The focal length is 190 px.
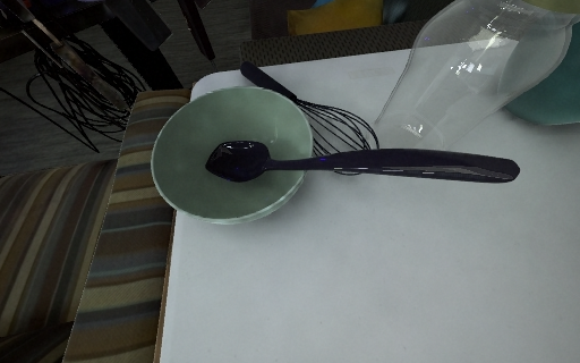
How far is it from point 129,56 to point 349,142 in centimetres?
60.3

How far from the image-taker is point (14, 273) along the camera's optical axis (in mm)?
426

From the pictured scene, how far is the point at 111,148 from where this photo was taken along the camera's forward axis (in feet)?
3.661

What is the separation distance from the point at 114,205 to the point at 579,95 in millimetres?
601

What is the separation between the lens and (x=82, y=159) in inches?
42.87

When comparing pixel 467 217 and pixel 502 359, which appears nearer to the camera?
pixel 502 359

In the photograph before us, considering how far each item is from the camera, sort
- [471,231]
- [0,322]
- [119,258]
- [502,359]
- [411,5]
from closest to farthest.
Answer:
[502,359]
[471,231]
[119,258]
[0,322]
[411,5]

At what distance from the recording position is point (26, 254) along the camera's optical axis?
443mm

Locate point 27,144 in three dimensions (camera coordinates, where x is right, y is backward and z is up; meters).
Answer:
(-1.590, -1.146, 0.223)

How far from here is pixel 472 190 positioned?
22.7 cm

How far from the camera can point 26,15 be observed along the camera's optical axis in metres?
0.272

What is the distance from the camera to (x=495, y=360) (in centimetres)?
16.2

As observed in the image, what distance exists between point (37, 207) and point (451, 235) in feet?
2.924

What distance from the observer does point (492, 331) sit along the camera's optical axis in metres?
0.170

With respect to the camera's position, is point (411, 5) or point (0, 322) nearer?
point (0, 322)

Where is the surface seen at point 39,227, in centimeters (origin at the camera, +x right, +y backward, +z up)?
(-62.9, -47.3, -11.5)

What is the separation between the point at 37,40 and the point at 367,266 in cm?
58.6
